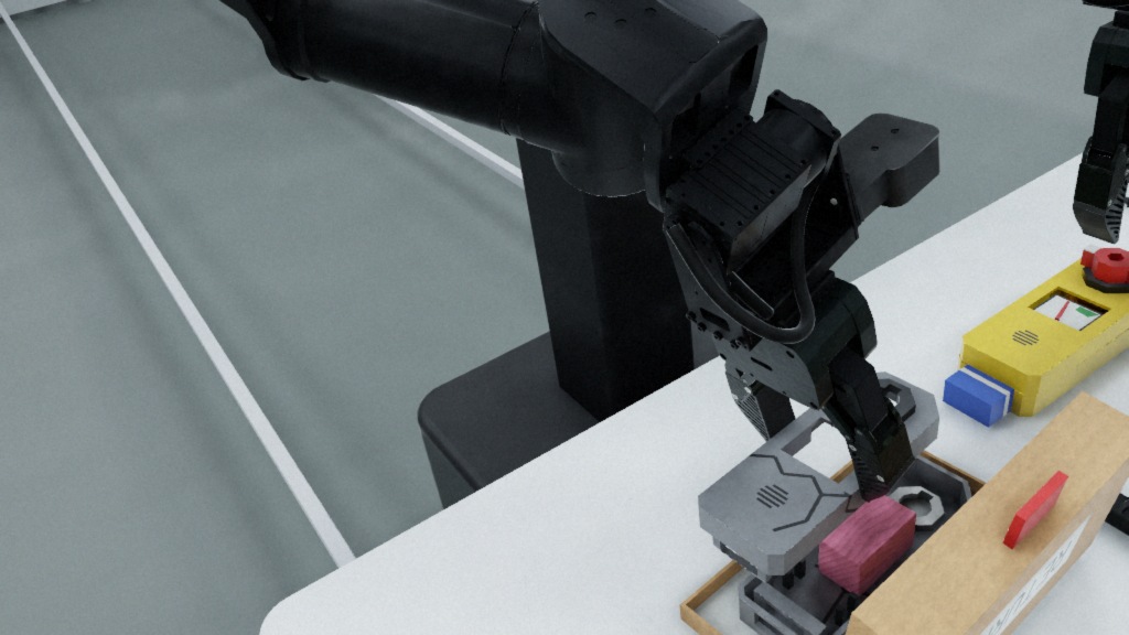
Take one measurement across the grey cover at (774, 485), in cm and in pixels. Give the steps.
Physical span ≈ 7.7 cm
Opposite edges: (749, 454), (819, 543)
Span in pixels = sqrt((819 - 749)^2 + (543 - 454)^2) = 113 px
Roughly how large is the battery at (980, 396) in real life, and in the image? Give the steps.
Physical span ≈ 5.3 cm
Opposite edges: (948, 378), (1008, 412)
Span in pixels = sqrt((1008 - 948)^2 + (412 - 378)^2) = 69 px
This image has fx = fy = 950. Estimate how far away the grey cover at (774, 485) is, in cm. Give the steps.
Distance = focal length * physical span / span in pixels = 950 * 7.7 / 113 = 64.7 cm
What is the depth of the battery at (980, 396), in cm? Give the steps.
Distance = focal length * physical span / span in pixels = 950 * 5.3 / 69 = 73.0 cm
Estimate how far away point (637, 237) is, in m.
1.248
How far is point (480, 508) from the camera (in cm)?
77.1
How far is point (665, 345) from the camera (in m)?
1.370
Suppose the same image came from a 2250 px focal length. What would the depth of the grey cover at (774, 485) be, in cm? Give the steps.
Distance = focal length * physical span / span in pixels = 2250 * 7.7 / 113 = 153.3 cm
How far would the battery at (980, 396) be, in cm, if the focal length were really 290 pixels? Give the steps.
Distance = focal length * physical span / span in pixels = 290 * 5.3 / 69 = 22.3 cm
